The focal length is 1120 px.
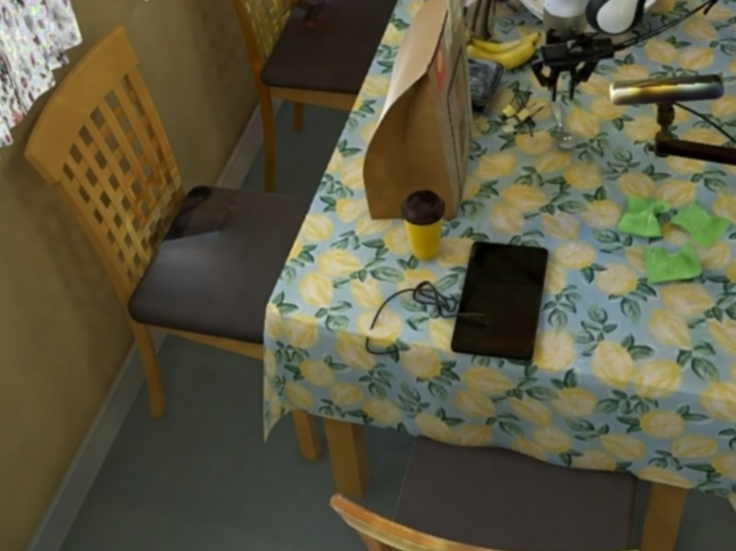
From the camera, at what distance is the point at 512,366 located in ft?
6.482

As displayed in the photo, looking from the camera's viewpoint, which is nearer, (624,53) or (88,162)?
(88,162)

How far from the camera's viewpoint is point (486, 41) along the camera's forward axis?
260.0 centimetres

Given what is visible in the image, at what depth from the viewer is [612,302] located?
6.666 feet

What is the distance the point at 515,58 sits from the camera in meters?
2.493

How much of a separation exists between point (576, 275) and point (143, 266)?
1.034 meters

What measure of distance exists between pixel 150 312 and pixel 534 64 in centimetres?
98.3

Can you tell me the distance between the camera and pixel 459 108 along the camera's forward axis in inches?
86.12

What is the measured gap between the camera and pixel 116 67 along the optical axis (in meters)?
2.421

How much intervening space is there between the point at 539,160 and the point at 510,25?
0.477m

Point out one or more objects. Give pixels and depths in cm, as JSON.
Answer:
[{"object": "brown paper bag", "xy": [422, 112], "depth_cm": 203.1}, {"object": "black tablet", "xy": [515, 318], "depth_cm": 201.7}, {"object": "chair", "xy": [325, 63], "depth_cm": 304.2}]

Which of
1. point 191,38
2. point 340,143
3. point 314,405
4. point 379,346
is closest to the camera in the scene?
point 379,346

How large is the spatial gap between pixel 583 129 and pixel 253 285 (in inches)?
31.15

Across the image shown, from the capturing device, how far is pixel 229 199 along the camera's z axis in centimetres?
267.7

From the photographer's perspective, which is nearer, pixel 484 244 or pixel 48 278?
pixel 484 244

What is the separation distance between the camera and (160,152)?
2.589 m

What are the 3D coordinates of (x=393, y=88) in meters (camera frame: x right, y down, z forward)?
(0.047, -0.355, 2.116)

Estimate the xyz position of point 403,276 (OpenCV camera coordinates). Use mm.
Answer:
(67, 2, 2125)
